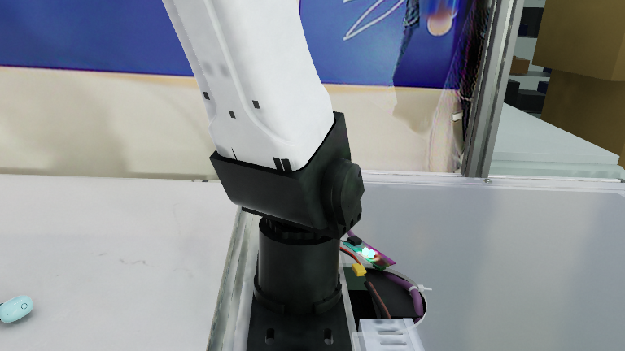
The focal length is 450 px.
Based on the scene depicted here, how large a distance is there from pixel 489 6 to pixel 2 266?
0.618 metres

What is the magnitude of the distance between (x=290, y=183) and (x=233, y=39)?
89 mm

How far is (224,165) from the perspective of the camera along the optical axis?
0.281 meters

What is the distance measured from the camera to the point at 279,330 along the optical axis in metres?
0.318

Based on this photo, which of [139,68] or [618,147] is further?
[618,147]

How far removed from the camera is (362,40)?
0.603m

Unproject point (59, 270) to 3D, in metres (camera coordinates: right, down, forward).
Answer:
(-0.215, 0.081, 0.384)

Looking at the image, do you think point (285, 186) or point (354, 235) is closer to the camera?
point (285, 186)

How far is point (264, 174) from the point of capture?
26.6 centimetres

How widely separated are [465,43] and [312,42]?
0.207m

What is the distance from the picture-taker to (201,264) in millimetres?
405

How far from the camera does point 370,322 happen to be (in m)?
0.340

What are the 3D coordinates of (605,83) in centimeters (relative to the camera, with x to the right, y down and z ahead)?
(105.9, -33.4, 163.8)

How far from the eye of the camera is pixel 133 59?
1.960 ft

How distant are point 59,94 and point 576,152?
0.828 meters

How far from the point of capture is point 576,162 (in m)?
0.787

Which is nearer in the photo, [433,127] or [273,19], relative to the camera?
[273,19]
